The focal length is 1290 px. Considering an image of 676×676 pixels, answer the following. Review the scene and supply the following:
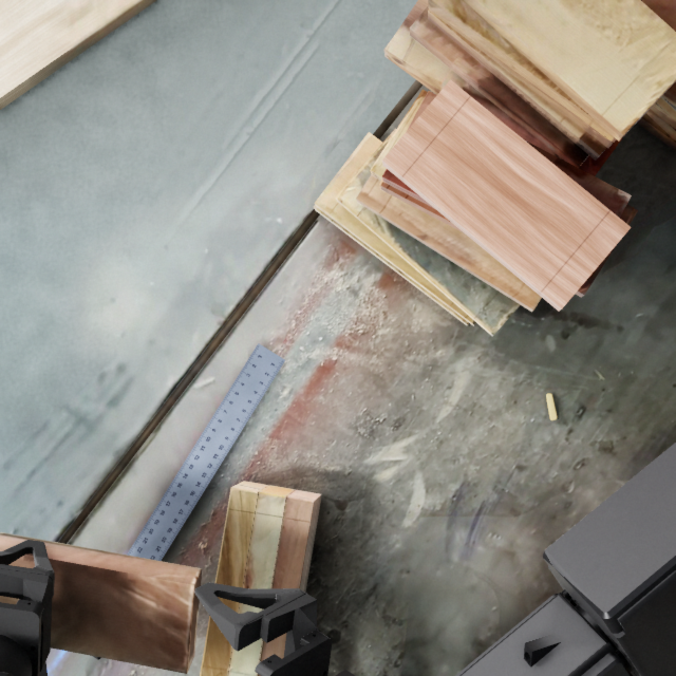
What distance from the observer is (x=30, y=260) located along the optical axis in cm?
122.0

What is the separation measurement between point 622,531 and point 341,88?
0.53 meters

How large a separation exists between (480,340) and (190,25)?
0.40 metres

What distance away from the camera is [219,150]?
3.974ft

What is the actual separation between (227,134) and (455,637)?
1.673 feet

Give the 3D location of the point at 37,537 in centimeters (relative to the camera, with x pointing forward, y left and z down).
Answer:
(120.9, 28.1, 18.6)

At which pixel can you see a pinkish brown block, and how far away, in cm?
[575, 231], 96.8 cm

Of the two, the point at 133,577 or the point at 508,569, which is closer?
the point at 133,577

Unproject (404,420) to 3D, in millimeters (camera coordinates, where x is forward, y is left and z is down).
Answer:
(1188, -61, 76)

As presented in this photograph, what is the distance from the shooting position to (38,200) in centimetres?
122.2

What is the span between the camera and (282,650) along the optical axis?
3.634ft

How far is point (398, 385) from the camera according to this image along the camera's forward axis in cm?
119.0

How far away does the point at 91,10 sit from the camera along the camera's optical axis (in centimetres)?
119.4

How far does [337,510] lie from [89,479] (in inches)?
9.22

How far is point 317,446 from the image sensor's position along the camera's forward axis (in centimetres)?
119.3

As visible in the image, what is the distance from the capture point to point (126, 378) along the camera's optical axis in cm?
120.9
